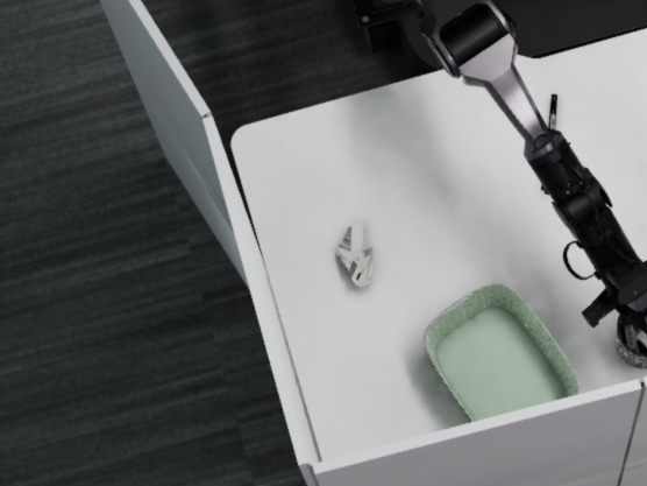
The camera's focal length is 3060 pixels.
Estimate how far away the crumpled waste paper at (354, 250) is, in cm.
427.4
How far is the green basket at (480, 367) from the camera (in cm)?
431.1
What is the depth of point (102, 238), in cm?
496.6
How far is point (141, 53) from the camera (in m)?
3.916
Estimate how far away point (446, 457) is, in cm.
361.0
